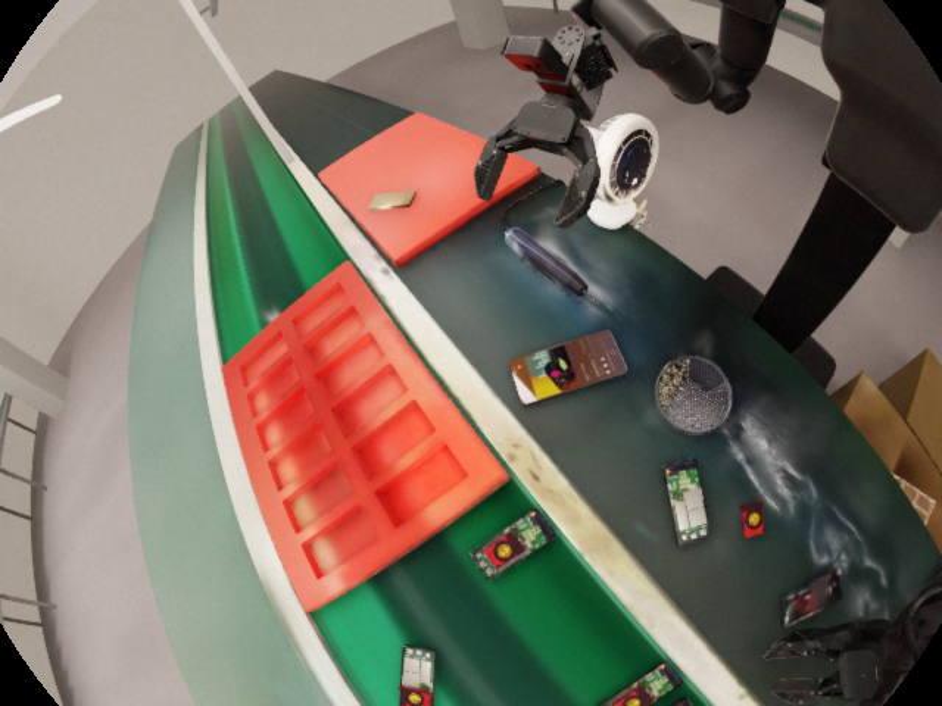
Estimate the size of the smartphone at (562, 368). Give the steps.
Real span: about 16.3 cm
Opposite edges: (515, 384), (619, 351)
Apparent span = sqrt((619 - 515)^2 + (384 - 351)^2) = 109 px
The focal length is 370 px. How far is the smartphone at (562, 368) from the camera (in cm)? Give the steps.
Distance from the camera = focal length * real span / apparent span = 370 * 16.3 / 109 = 55.3 cm
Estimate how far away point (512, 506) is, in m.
0.479
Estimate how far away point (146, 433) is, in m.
0.735
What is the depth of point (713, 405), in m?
0.449
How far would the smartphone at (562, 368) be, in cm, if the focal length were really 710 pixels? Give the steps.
Distance from the camera = focal length * real span / apparent span = 710 * 16.3 / 109 = 106.2 cm
